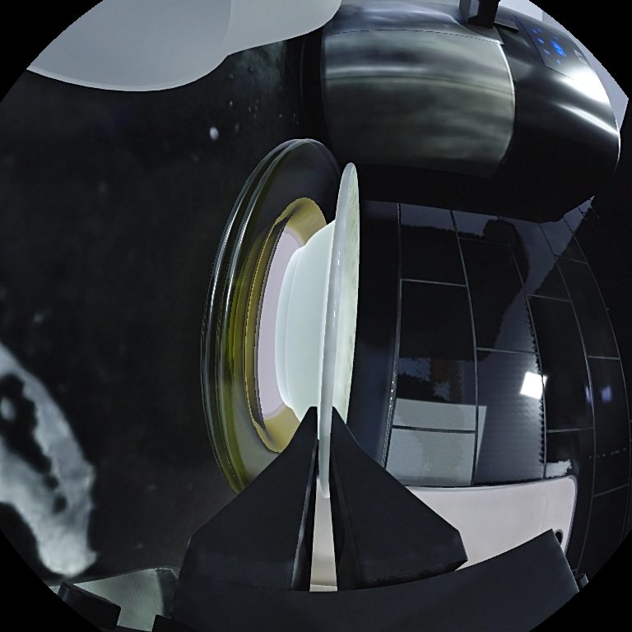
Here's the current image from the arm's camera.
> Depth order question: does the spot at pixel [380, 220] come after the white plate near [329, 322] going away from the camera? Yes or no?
Yes
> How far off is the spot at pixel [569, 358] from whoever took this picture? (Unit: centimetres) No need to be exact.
Roughly 25 centimetres.
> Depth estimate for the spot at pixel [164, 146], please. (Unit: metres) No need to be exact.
0.07 metres, roughly.
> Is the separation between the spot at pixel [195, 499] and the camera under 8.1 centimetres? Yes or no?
No
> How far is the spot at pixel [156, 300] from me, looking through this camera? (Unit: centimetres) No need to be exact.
It's about 8 centimetres away.
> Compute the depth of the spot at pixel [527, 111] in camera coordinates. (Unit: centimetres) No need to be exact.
Close to 12 centimetres.
